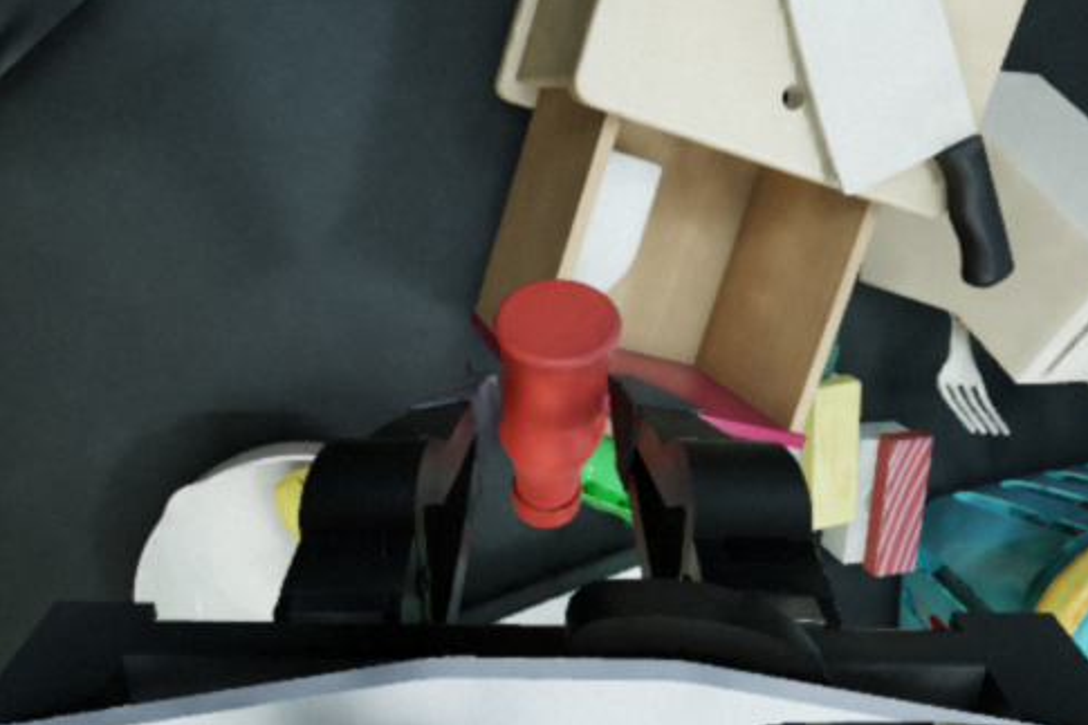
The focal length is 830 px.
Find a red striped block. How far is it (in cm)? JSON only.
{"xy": [893, 519], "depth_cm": 42.3}
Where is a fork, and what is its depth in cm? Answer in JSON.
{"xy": [956, 375], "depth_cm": 36.4}
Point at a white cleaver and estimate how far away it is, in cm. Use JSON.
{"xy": [869, 10], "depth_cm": 26.3}
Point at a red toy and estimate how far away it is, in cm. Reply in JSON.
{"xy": [568, 353], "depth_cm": 19.1}
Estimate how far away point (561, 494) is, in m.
0.232
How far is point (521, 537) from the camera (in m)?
0.402
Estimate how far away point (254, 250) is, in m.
0.338
